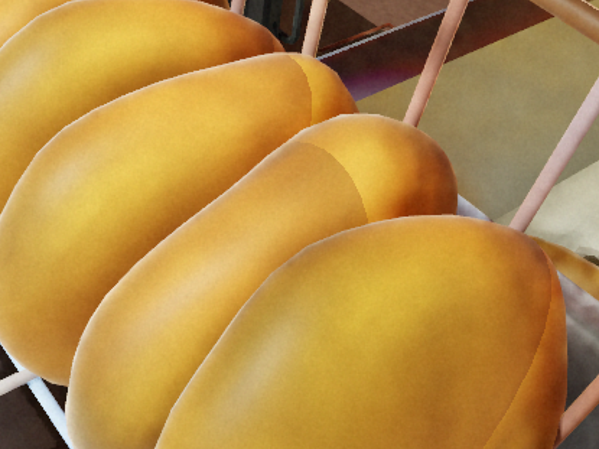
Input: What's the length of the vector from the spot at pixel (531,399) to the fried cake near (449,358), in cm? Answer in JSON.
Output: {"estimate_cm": 2.8}
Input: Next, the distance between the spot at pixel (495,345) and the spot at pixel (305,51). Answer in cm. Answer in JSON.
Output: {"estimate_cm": 8.4}
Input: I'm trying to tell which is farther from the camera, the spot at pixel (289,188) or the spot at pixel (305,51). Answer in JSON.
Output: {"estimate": "spot at pixel (305,51)"}
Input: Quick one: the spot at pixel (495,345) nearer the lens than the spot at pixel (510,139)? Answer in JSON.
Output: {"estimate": true}
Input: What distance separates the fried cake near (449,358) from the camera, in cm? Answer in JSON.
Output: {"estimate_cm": 14.9}
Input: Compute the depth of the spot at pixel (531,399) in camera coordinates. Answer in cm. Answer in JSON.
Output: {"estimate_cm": 16.9}
